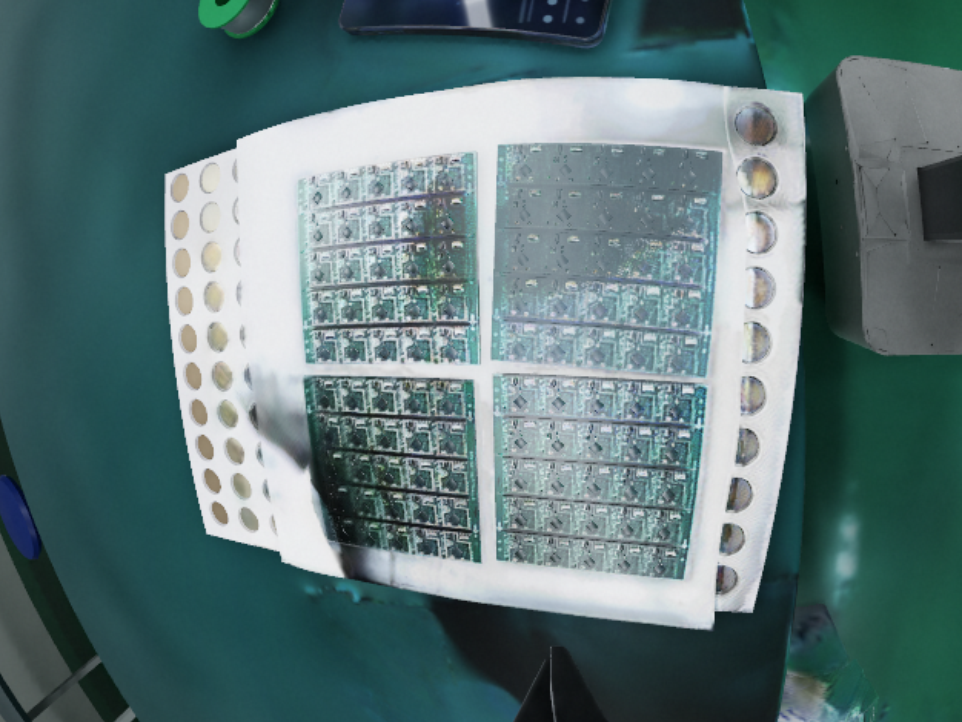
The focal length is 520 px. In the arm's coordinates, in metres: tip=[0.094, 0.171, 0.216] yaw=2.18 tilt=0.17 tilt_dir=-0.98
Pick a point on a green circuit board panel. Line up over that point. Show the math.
Green circuit board panel: at (394, 306)
Going straight down, the gripper lands at: (612, 425)
Error right in the picture: about -0.122 m
Error up in the picture: about 0.062 m
Picture right, in the arm's axes = (cos(yaw), sin(yaw)) = (cos(2.18), sin(2.18)) = (-0.572, 0.820)
Picture up, in the arm's axes = (-sin(yaw), cos(yaw)) = (-0.820, -0.572)
Move = error right * picture right + error up * picture up = -0.122 * (-0.572, 0.820) + 0.062 * (-0.820, -0.572) = (0.019, -0.136) m
New position = tip + move = (0.094, 0.171) + (0.019, -0.136) = (0.113, 0.035) m
Length of the move = sqrt(0.019^2 + (-0.136)^2) = 0.137 m
Lined up already (within 0.02 m)? 0.137 >= 0.02, so no
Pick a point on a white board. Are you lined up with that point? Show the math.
White board: at (762, 132)
Going straight down, the gripper lands at: (612, 425)
Error right in the picture: about 0.073 m
Error up in the picture: about 0.159 m
Picture right, in the arm's axes = (cos(yaw), sin(yaw)) = (cos(2.18), sin(2.18)) = (-0.572, 0.820)
Picture up, in the arm's axes = (-sin(yaw), cos(yaw)) = (-0.820, -0.572)
Move = error right * picture right + error up * picture up = 0.073 * (-0.572, 0.820) + 0.159 * (-0.820, -0.572) = (-0.172, -0.031) m
New position = tip + move = (0.094, 0.171) + (-0.172, -0.031) = (-0.078, 0.140) m
Length of the move = sqrt((-0.172)^2 + (-0.031)^2) = 0.175 m
Lined up (within 0.02 m)? 0.175 >= 0.02, so no
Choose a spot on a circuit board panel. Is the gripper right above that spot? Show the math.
Circuit board panel: at (624, 289)
Going straight down, the gripper lands at: (612, 425)
Error right in the picture: about 0.002 m
Error up in the picture: about 0.072 m
Picture right, in the arm's axes = (cos(yaw), sin(yaw)) = (cos(2.18), sin(2.18)) = (-0.572, 0.820)
Picture up, in the arm's axes = (-sin(yaw), cos(yaw)) = (-0.820, -0.572)
Move = error right * picture right + error up * picture up = 0.002 * (-0.572, 0.820) + 0.072 * (-0.820, -0.572) = (-0.060, -0.040) m
New position = tip + move = (0.094, 0.171) + (-0.060, -0.040) = (0.034, 0.131) m
Length of the move = sqrt((-0.060)^2 + (-0.040)^2) = 0.072 m
Lined up (within 0.02 m)? 0.072 >= 0.02, so no
